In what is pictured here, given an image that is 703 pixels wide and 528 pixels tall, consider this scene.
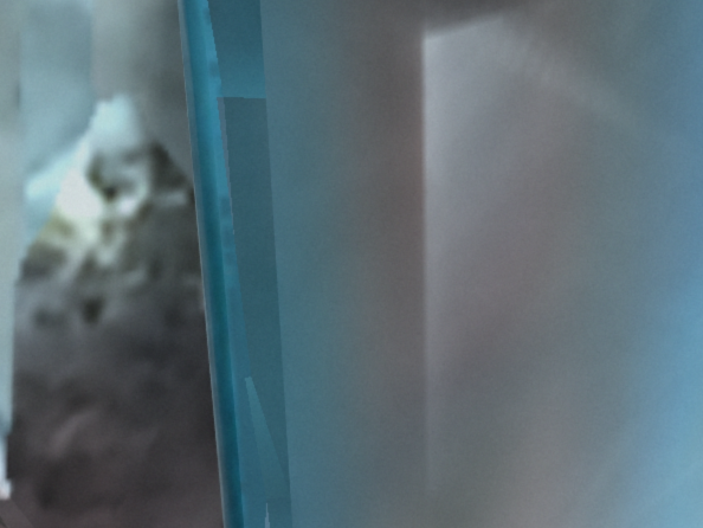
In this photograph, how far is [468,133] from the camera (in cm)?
15.7

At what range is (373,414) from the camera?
157 mm

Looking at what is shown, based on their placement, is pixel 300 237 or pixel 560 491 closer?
pixel 300 237

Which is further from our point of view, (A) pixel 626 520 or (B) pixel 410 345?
(A) pixel 626 520

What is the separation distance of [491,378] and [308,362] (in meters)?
0.037

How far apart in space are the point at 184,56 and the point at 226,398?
0.037m

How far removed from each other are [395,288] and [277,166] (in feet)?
0.086

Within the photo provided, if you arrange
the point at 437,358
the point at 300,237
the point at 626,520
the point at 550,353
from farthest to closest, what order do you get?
1. the point at 626,520
2. the point at 550,353
3. the point at 437,358
4. the point at 300,237

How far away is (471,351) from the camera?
169 millimetres

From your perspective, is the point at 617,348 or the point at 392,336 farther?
the point at 617,348

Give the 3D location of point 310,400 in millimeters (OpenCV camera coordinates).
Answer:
(-5, 15, 148)

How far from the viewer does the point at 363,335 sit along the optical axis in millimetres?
152

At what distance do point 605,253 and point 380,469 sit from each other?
0.165ft

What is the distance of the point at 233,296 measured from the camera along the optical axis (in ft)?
0.456

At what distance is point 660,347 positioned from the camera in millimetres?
208

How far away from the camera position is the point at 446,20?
14.9 cm

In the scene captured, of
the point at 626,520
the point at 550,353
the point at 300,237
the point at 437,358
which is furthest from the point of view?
the point at 626,520

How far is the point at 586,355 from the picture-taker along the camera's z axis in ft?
0.627

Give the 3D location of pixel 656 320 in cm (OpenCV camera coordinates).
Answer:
(4.8, 0.9, 20.5)

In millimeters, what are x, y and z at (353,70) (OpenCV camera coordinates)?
(0, -20, 139)

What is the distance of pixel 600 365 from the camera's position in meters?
0.195
